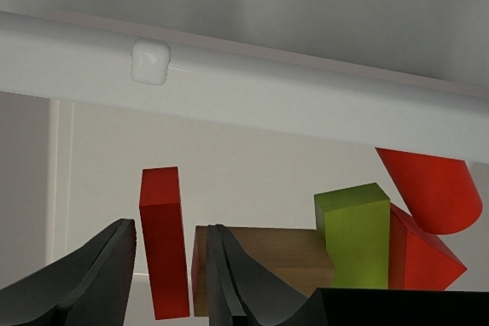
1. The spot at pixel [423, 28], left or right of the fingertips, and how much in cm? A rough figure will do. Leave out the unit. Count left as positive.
-9
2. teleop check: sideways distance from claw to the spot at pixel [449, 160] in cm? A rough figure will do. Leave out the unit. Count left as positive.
-9
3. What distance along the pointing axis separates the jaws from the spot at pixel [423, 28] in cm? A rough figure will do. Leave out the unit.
5
